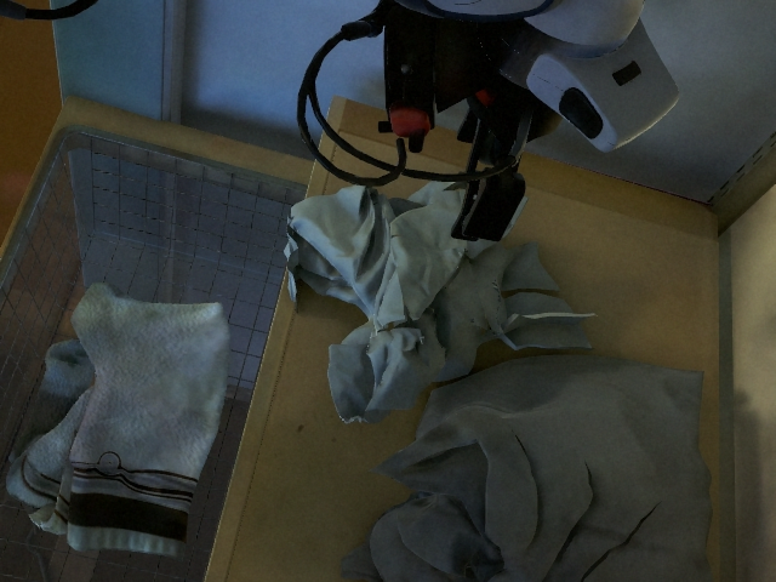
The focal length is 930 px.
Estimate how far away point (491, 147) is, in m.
0.628
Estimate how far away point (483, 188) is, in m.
0.619
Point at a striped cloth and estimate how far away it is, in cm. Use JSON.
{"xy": [101, 495], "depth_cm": 100.0}
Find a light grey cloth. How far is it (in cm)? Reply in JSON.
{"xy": [337, 264], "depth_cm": 78.4}
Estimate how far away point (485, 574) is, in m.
0.722
